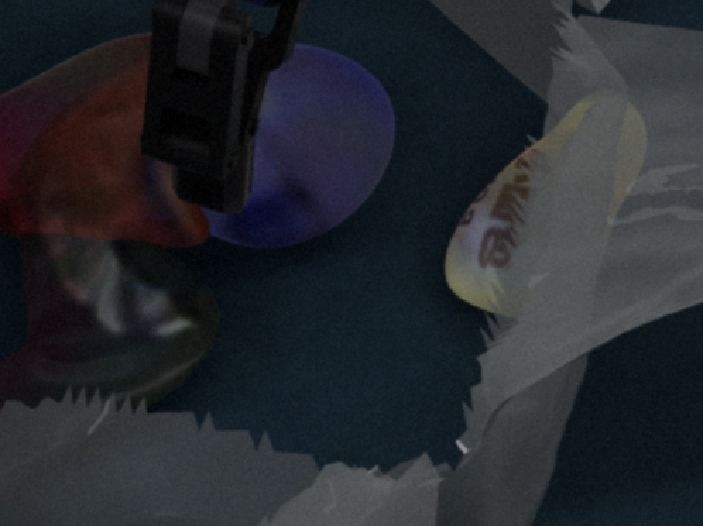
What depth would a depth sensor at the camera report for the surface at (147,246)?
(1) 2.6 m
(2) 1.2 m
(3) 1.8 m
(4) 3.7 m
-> 2
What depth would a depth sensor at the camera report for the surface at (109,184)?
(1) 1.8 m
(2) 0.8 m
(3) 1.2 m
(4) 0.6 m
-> 3
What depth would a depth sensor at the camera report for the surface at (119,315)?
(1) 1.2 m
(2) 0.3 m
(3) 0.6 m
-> 1
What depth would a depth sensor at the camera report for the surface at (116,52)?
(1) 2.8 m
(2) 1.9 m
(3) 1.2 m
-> 3
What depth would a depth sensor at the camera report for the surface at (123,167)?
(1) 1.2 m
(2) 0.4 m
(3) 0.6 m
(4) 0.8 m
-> 1
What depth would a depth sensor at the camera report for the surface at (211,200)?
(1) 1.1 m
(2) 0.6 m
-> 1
